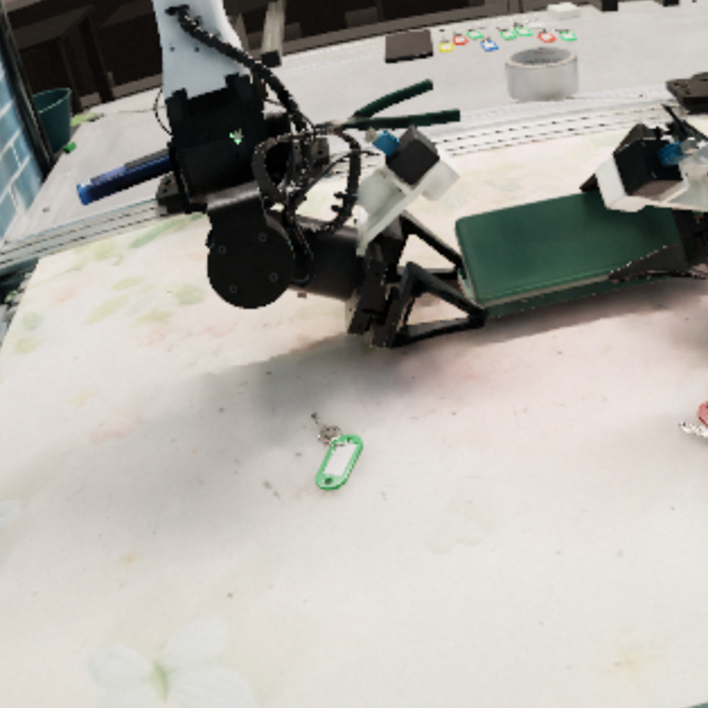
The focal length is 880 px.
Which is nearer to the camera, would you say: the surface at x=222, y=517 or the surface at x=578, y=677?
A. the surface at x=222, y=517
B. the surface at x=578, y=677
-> B
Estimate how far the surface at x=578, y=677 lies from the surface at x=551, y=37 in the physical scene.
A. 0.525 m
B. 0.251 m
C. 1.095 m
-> C
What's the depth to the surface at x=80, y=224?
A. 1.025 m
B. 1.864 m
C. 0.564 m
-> A
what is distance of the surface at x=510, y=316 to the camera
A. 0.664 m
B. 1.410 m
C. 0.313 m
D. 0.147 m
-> A
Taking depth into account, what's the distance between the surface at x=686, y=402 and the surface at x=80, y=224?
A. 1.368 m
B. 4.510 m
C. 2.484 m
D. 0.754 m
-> D
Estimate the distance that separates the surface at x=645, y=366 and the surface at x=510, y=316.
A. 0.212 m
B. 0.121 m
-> B
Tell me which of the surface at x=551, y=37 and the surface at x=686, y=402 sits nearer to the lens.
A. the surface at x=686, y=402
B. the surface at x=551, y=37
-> A
